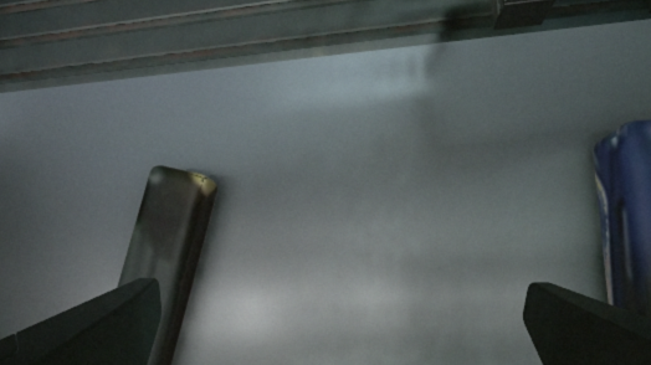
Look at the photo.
<question>How far must the arm move sideways so the gripper is aligned with the surface at (81, 238) in centimeters? Answer in a sentence.</question>
<answer>I need to move sideways to line up with the surface at (81, 238), and the move is 17.0cm to the left.</answer>
<question>the surface at (113, 191) less than 60cm from the end effector fingertips
Yes or no?</question>
<answer>yes</answer>
<question>How far does the camera sit from the surface at (81, 238) in centimeters? Answer in a sentence.</question>
<answer>The surface at (81, 238) lies at roughly 33.8cm from the camera.</answer>
